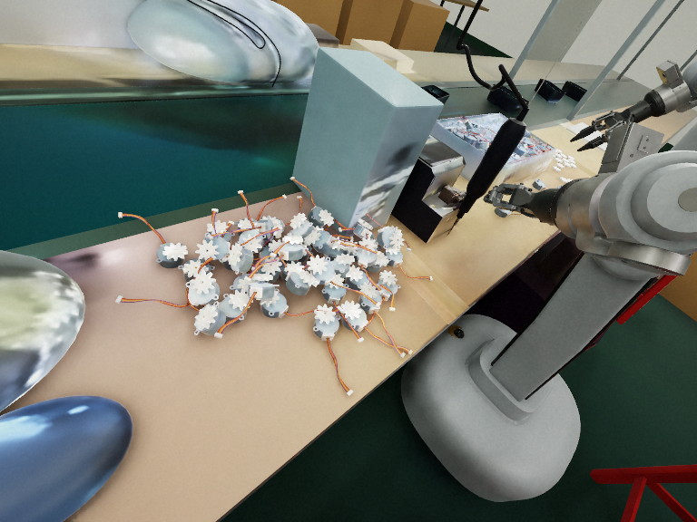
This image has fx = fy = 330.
Give the 3D distance separating the motor at <168, 256> and the electric screwdriver at <516, 127>. 59.7 cm
Could you estimate how far the motor at <168, 256> is from the camera? 48.5 cm
Camera-to-electric screwdriver at <516, 127> range? 56.7 cm
